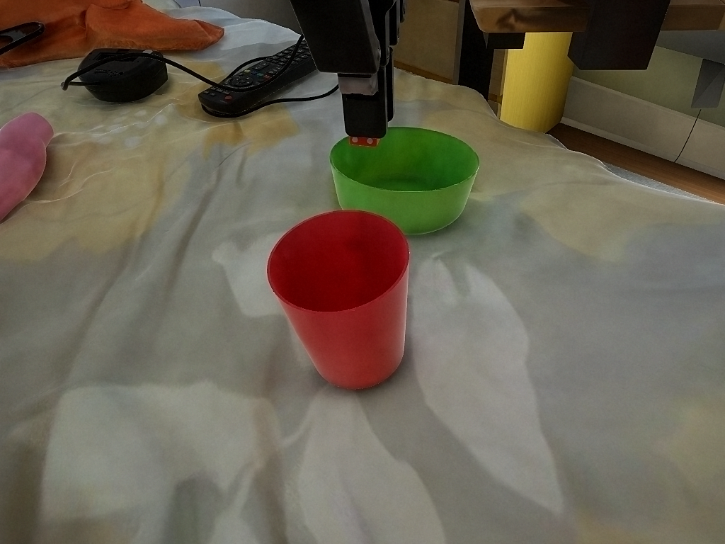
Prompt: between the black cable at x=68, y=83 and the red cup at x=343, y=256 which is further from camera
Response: black cable

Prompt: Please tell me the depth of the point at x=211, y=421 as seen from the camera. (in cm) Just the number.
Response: 31.9

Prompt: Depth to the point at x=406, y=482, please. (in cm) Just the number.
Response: 28.7

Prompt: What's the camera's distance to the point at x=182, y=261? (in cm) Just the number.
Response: 42.7

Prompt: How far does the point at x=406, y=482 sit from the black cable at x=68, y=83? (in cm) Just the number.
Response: 43.8

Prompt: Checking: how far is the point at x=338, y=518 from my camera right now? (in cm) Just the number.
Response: 26.3

